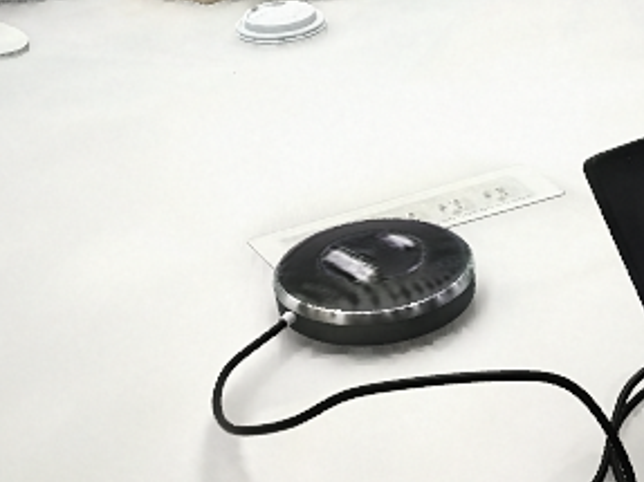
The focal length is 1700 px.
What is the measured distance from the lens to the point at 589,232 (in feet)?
4.052

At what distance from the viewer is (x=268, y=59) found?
162.2 centimetres

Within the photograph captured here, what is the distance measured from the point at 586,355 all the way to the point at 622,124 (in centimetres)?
36.9

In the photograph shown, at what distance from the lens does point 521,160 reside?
1.359 m

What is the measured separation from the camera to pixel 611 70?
1509 millimetres

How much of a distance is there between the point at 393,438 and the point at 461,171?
0.376m

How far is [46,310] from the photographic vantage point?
1.220 metres

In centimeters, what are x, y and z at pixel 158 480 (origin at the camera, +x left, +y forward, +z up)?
(9.5, 101.6, -14.1)

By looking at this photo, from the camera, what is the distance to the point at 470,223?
4.164 feet

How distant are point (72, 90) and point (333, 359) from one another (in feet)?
1.911

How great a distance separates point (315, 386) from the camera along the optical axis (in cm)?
108.8

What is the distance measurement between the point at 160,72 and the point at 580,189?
489 mm

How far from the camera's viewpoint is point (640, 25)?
5.257 ft

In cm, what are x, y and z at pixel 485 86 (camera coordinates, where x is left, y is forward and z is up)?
(-14.6, 150.6, 13.8)

